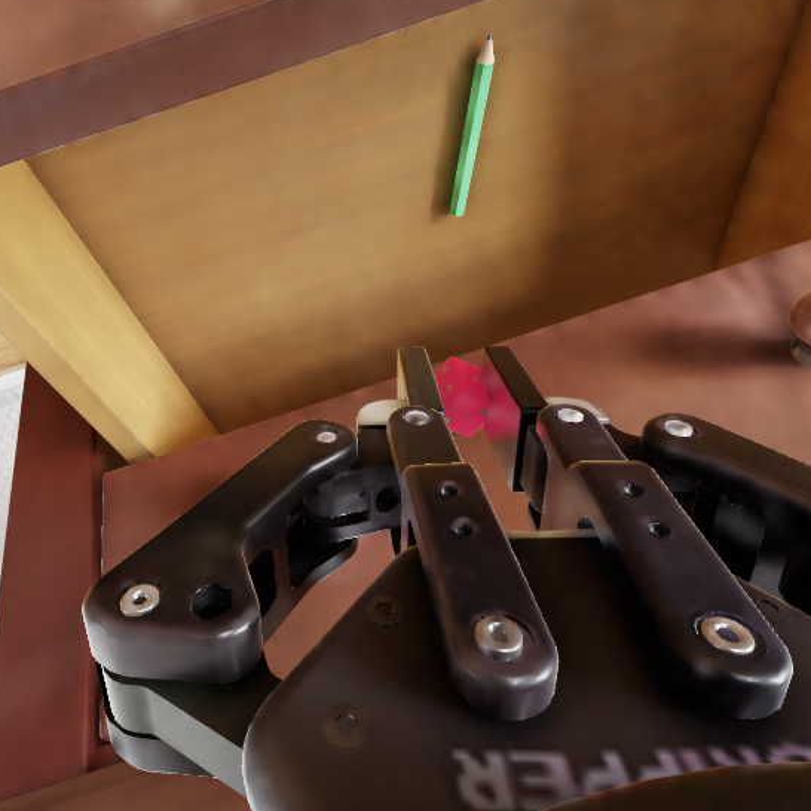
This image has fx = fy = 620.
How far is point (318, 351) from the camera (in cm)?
36.8
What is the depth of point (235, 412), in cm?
39.3
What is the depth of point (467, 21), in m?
0.243
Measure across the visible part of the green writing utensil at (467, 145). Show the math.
Physical size ≈ 8.4 cm
Endpoints: (454, 215), (490, 32)
Size in the image = √((490 − 454)² + (215 − 32)²) = 187 px
